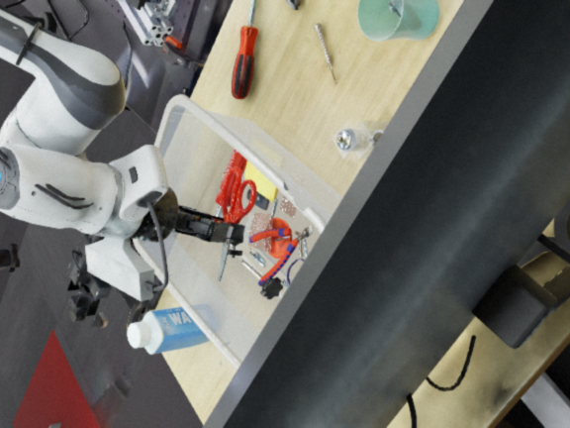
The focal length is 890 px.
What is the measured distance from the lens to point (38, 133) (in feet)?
3.38

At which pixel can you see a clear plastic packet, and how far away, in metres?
[263, 221], 1.370 metres

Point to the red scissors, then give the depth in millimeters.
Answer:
(237, 209), 1210 millimeters

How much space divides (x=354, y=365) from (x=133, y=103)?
3.606 ft

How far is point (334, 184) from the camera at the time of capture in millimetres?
1266

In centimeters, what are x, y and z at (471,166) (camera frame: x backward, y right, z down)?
(-57.6, 12.1, -3.0)

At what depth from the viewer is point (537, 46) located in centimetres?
51.8

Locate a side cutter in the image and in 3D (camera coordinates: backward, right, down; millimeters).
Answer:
[303, 235], at (-1307, 27, 31)

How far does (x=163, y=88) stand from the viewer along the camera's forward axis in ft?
5.29

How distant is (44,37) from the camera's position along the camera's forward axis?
1.01 m

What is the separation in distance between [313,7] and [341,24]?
0.07 meters

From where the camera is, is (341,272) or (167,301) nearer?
(341,272)

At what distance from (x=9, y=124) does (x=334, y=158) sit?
453mm

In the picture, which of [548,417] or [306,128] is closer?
[306,128]

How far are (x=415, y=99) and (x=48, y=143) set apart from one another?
2.066 feet

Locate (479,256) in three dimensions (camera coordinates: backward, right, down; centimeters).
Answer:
(-70.8, 15.5, 3.4)

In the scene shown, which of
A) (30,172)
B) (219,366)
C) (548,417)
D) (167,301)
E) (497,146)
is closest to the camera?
(497,146)

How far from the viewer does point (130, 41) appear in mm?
1674

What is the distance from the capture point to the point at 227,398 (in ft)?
2.18

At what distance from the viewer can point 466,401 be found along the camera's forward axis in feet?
3.64
